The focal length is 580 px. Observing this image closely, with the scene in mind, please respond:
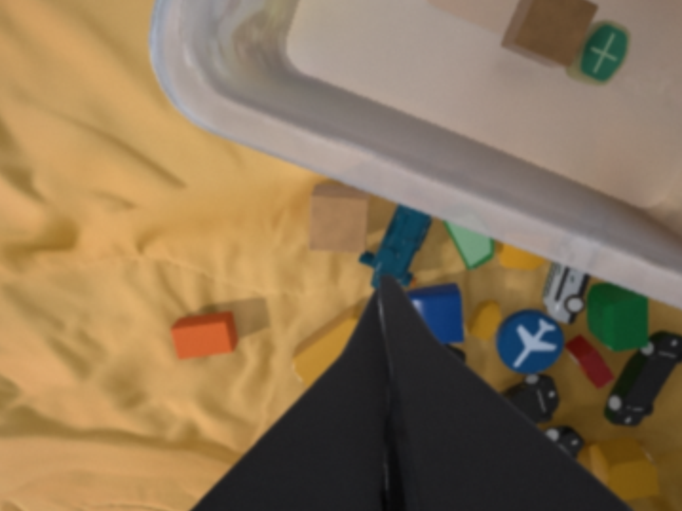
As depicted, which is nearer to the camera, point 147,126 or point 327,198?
point 327,198

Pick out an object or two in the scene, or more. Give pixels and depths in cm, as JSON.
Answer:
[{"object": "brown wooden cube", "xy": [335, 208], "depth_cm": 29.8}, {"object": "small red block", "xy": [591, 358], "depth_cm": 32.8}, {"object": "overturned toy car", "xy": [639, 386], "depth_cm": 34.0}, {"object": "green toy brick", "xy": [606, 301], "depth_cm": 31.6}, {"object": "small yellow toy brick", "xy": [485, 316], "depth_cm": 33.4}, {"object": "orange toy brick", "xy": [223, 325], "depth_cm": 33.6}]

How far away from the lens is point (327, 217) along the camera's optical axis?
0.984ft

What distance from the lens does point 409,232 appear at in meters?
0.312

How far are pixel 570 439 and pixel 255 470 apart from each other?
1.121 ft

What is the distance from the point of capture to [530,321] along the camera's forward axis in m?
0.338

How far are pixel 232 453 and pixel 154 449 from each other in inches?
1.94

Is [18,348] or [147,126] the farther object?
[18,348]

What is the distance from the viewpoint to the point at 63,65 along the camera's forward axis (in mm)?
311

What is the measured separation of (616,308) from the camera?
0.311 m

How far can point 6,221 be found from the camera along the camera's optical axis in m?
0.340

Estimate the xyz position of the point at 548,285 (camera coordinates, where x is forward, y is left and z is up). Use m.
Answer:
(0.323, -0.117, -0.017)

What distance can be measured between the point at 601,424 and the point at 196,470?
265 mm

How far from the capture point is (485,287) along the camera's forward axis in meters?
0.343

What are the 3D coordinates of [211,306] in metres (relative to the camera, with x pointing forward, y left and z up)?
(0.352, 0.076, -0.030)

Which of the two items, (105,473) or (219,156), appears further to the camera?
(105,473)

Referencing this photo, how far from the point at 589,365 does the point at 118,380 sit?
0.284 m

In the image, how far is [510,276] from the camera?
0.340 meters
